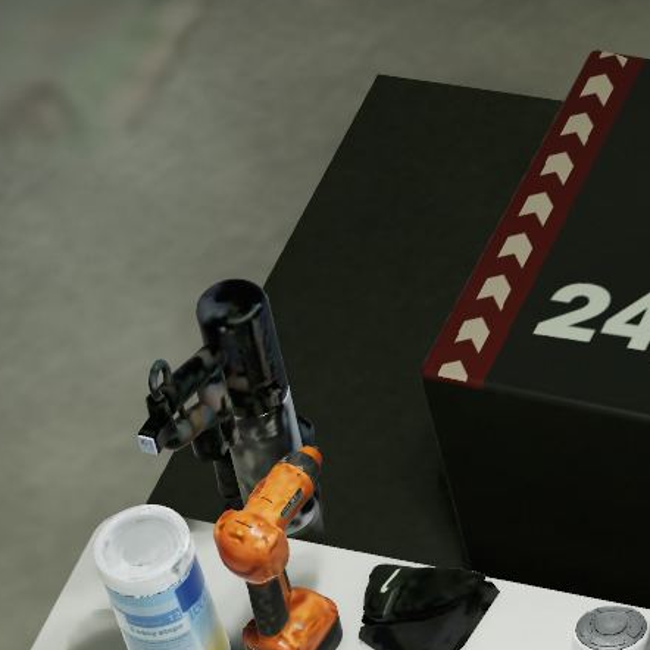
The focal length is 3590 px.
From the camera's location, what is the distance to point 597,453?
186.03 inches

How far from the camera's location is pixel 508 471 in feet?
15.881

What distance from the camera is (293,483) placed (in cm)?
383.9

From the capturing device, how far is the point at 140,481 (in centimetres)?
538.6

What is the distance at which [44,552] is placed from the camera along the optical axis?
17.473ft

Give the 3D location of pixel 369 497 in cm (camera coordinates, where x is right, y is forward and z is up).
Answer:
(6.6, 527.0, -25.4)

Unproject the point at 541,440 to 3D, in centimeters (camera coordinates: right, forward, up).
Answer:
(28.7, 475.5, -15.3)

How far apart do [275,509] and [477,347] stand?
0.996m

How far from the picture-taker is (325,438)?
5364mm

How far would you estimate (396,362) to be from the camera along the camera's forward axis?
544.3 centimetres

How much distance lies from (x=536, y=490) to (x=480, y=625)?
88.4 centimetres

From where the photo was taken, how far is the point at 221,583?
408.5cm
